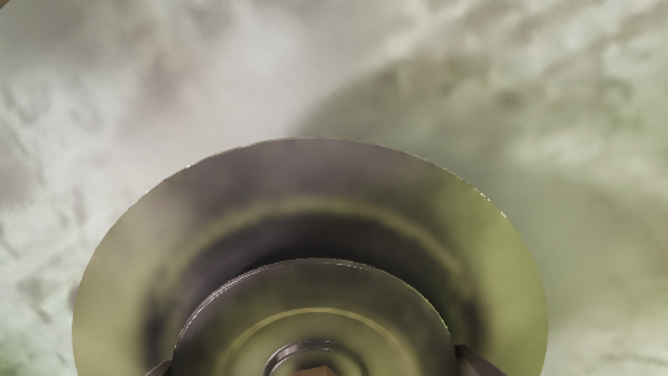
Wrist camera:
**In this picture, how far from the camera is the surface at 119,264? Roughly is fine. Use a full sentence.**
In camera coordinates, the surface at 119,264 has a depth of 10 cm.

**How far away from the viewer does the surface at 461,256 sit? Roughly is fine. Tell me briefly.**
The surface at 461,256 sits 10 cm from the camera.

**Where along the depth axis is the surface at 260,320, counting from the camera? Roughly is fine. Use a full sentence.**
The z-distance from the camera to the surface at 260,320 is 10 cm.

**does the surface at 385,341 sit further than 4.6 cm away from the lens
(yes/no)**
yes

**distance from camera to the surface at 500,303? Roughly is fine. Use a full sentence.**
Looking through the camera, the surface at 500,303 is about 11 cm away.

**I want to know how far the surface at 411,353 is from the camera. Roughly is fine. Tell me briefly.**
The depth at the surface at 411,353 is 10 cm.

